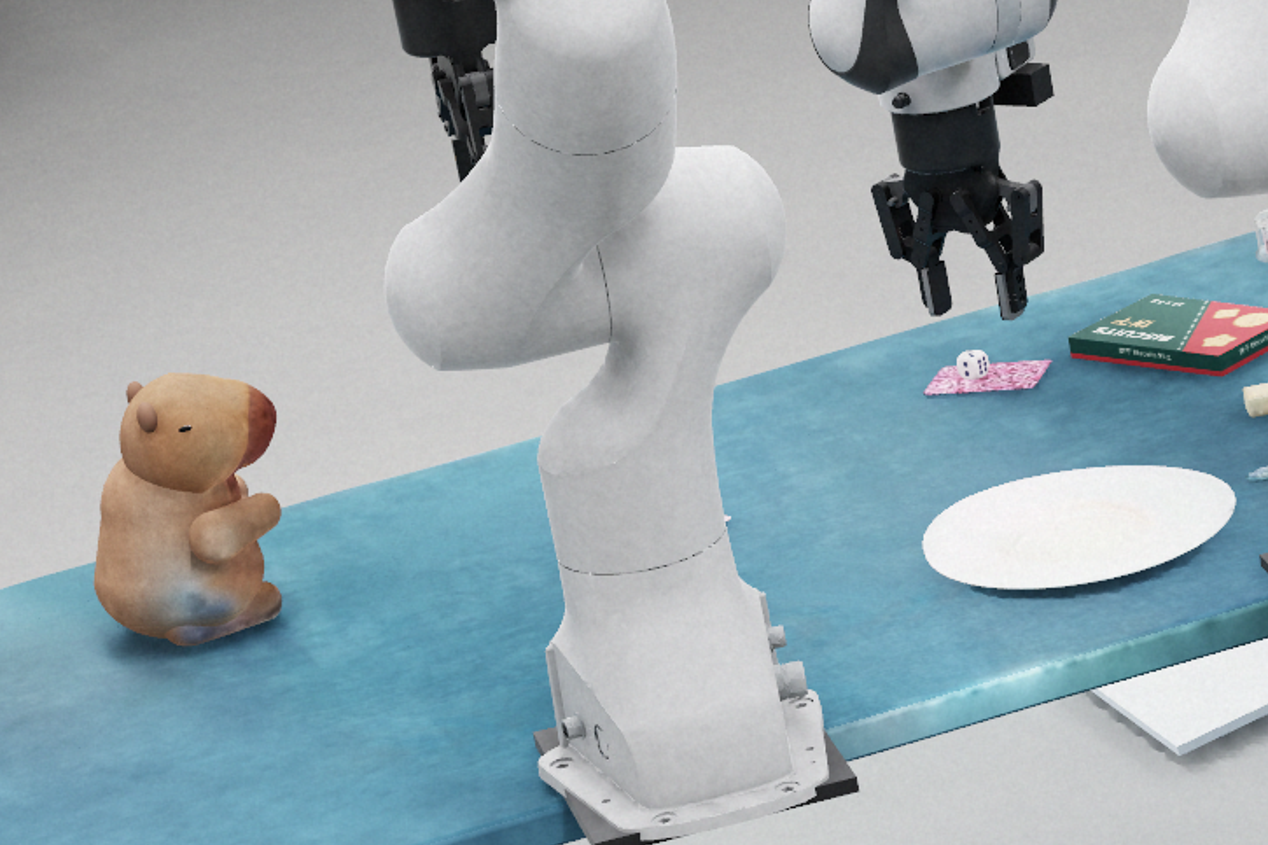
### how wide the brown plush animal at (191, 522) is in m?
0.13 metres

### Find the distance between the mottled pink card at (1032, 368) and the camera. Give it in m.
4.43 metres

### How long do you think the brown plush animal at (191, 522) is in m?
0.19 metres

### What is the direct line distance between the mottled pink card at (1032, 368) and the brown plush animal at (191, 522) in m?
0.66 metres

